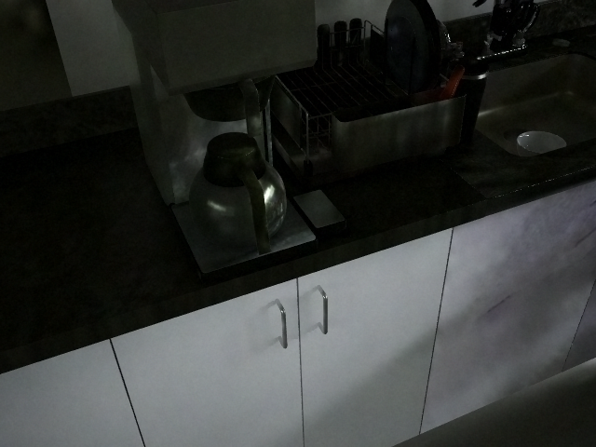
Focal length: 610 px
<question>Would you mind estimating how wide the rack @ [377, 143] is? Measure in cm.</question>
<answer>Something like 11.9 cm.</answer>
<question>How much does the rack @ [377, 143] measure along its longest side? Measure in cm.</question>
<answer>About 27.4 cm, I think.</answer>
<question>Does the coffee jug measure less than 7.7 cm from side to side?</question>
<answer>No</answer>
